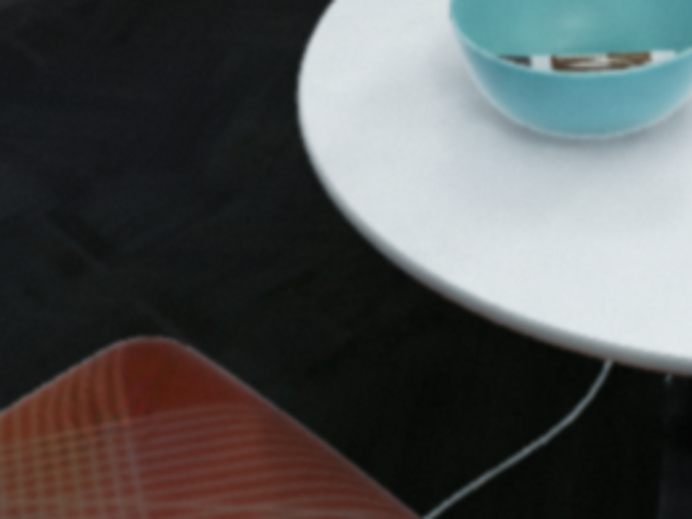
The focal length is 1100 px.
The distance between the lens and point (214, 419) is 3 feet.
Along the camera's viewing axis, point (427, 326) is 5 feet out.
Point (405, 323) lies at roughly 5 feet from the camera.
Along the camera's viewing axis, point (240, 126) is 7 feet out.
